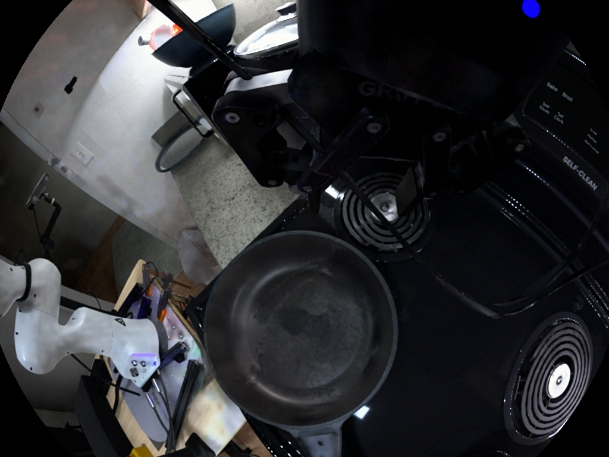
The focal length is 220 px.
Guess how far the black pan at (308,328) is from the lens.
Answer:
around 301 mm
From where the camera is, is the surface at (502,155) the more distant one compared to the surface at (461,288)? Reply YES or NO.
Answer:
NO
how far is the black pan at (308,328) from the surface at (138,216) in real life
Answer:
around 1177 mm
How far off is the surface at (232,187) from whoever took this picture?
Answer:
around 587 mm
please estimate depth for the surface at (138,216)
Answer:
around 1001 mm
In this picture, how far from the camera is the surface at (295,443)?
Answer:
around 234 mm
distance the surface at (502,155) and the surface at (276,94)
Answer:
around 103 mm
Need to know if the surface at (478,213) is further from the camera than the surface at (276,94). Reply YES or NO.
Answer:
YES
